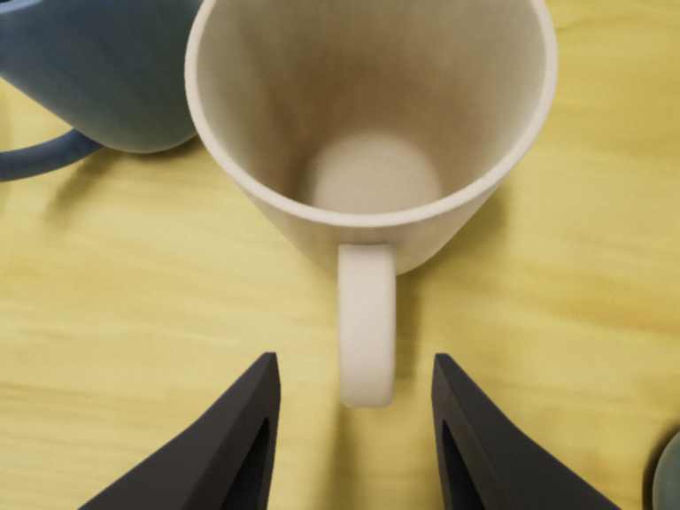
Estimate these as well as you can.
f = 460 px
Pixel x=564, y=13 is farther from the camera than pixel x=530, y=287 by 3.4 cm.
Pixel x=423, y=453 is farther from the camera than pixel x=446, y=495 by 8.2 cm.
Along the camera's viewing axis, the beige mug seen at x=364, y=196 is 20.3 cm out.
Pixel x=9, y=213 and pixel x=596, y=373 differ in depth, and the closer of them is pixel x=596, y=373.
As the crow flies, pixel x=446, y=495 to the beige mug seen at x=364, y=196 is 13.2 cm.
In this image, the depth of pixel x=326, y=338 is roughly 19.2 cm.
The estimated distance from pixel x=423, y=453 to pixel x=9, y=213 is 21.6 cm.
